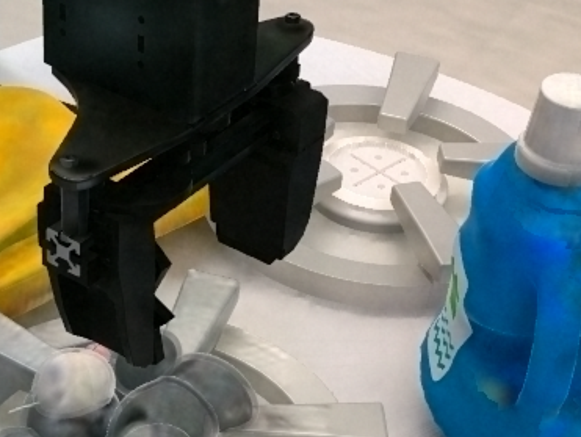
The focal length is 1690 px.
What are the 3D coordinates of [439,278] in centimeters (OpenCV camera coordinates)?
(5.0, 2.0, 56.2)

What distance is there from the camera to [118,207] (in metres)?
0.39

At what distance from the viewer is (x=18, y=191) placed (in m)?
0.55

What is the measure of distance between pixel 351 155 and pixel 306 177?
0.17 meters

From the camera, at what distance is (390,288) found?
57.0 centimetres

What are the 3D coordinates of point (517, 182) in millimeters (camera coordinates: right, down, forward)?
(63, -10, 466)

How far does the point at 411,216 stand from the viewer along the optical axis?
581 mm

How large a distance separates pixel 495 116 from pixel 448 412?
21.5cm

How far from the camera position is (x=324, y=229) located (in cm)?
60.5

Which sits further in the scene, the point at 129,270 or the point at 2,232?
the point at 2,232

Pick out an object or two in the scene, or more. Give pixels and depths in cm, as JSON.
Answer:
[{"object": "grey plush toy", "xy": [97, 398], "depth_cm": 47.3}, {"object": "blue detergent bottle", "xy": [512, 292], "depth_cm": 47.0}]

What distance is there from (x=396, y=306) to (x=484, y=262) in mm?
104

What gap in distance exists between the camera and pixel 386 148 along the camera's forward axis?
63.4cm

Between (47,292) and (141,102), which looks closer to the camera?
(141,102)

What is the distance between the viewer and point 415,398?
54.0 centimetres

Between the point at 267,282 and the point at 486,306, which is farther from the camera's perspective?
the point at 267,282

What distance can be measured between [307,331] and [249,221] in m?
0.10

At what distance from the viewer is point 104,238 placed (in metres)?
0.40
